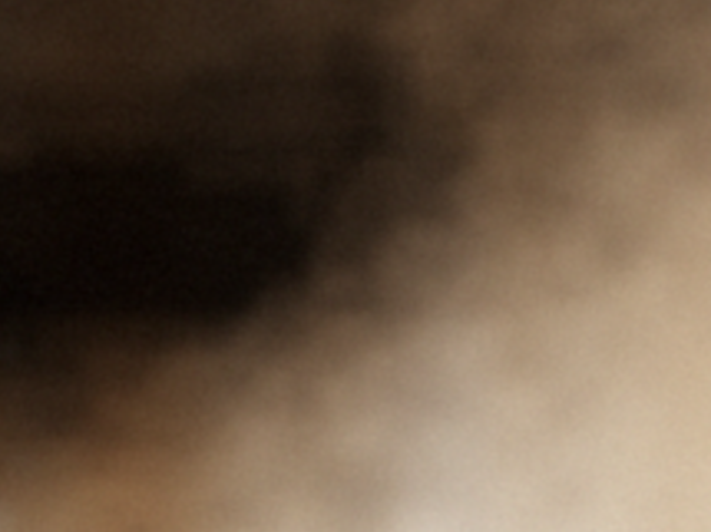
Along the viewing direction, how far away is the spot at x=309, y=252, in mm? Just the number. 96
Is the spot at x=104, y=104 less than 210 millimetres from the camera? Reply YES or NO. YES
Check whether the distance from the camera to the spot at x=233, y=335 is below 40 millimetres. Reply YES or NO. NO
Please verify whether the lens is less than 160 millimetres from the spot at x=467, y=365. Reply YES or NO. YES
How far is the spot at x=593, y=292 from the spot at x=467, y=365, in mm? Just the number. 8
